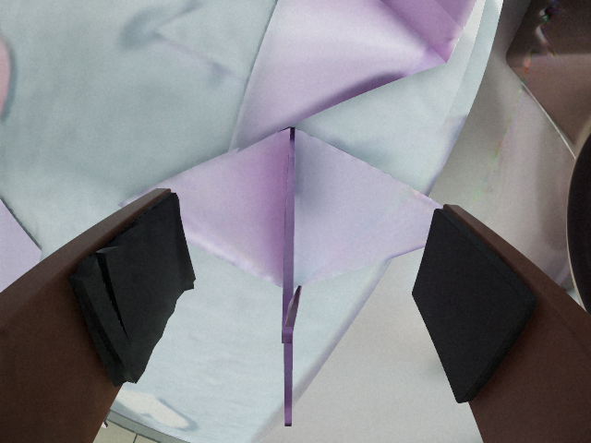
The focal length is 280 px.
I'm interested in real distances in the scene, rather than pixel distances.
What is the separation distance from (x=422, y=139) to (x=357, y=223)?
0.125ft

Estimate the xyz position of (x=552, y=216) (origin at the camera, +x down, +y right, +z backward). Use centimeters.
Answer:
(-1.6, 79.0, -60.1)

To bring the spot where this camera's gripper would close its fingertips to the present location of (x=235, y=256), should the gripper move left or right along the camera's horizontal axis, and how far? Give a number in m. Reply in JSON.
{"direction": "left", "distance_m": 0.025}

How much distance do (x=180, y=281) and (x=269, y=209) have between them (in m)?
0.043

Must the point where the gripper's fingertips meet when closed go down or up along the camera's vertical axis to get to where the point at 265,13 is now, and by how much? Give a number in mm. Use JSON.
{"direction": "up", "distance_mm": 74}

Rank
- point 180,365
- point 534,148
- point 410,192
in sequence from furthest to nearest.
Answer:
point 534,148 > point 180,365 > point 410,192

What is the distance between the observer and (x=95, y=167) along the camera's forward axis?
0.095 meters

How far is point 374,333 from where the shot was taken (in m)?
0.776

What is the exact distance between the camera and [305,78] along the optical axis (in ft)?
0.259

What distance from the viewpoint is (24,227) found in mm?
109

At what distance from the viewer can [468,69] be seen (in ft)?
0.248

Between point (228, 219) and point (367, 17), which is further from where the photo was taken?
point (228, 219)

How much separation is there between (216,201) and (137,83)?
54mm

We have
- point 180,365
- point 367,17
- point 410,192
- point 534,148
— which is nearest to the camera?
point 367,17

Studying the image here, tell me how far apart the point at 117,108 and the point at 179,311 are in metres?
0.095

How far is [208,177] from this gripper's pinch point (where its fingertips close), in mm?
48

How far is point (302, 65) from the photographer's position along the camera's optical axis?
0.254 feet

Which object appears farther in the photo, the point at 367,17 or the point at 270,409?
the point at 270,409

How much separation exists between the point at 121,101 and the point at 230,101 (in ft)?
0.145

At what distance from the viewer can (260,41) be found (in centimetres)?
7.7

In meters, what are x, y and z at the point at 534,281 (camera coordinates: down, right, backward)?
(0.009, 0.036, -0.030)

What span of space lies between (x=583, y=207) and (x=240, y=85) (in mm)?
626

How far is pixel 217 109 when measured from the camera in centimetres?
8.6

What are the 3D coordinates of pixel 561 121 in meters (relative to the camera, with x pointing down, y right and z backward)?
(-0.253, 0.672, -0.442)

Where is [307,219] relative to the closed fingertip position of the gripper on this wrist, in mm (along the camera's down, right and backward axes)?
(-7, 2, -33)

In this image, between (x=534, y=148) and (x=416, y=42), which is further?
(x=534, y=148)

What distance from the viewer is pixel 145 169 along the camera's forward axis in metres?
0.095
